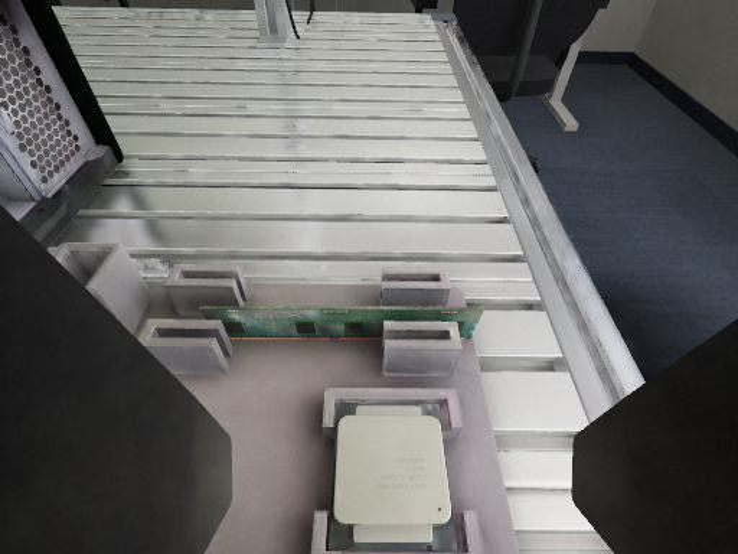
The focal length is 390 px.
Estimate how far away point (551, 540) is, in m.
0.17
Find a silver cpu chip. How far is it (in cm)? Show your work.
Position in the image: (385, 476)
Edges: (333, 476), (448, 476)
Size in pixels = 448 - 333 = 115 px
True size ~ 4.3 cm
Distance = focal length * true size / size in pixels = 390 * 4.3 / 115 = 14.6 cm
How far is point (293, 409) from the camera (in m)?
0.18
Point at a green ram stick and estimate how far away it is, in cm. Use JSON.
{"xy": [369, 319], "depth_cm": 19.1}
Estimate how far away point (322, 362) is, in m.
0.20
